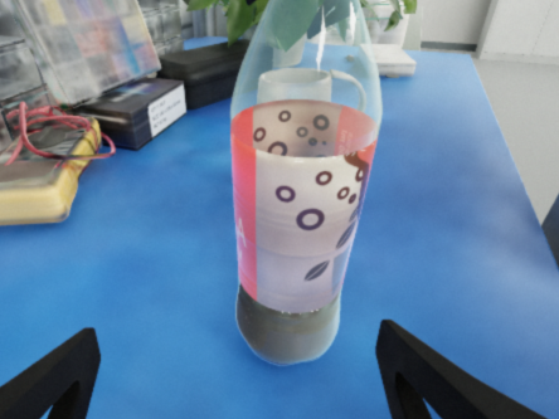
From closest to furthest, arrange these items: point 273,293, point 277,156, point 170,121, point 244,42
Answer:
point 277,156
point 273,293
point 170,121
point 244,42

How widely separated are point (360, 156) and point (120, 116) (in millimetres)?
367

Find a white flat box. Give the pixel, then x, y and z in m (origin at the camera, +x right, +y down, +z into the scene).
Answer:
(384,55), at (0.216, -0.324, 0.787)

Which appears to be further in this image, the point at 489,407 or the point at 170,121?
the point at 170,121

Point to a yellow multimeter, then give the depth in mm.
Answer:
[23, 180], 304 mm

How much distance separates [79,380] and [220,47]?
624 mm

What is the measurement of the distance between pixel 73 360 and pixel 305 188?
96 millimetres

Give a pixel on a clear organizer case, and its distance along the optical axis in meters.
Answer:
[68,42], 0.400 meters

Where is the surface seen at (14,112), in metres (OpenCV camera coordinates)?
(-0.297, -0.109, 0.380)

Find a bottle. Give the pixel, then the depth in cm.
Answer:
(304, 39), 12.4 cm

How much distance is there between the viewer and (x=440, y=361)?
0.304ft

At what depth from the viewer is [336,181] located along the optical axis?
0.147 m

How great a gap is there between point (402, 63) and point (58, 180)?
0.665m

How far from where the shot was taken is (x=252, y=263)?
0.183m

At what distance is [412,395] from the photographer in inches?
4.23

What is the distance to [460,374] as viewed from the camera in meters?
0.087

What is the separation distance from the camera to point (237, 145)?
0.152m

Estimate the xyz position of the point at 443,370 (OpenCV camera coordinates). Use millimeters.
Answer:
(36, 36, 89)

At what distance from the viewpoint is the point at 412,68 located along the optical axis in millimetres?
746

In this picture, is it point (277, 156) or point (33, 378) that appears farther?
point (277, 156)

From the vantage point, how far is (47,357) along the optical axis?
0.296 ft
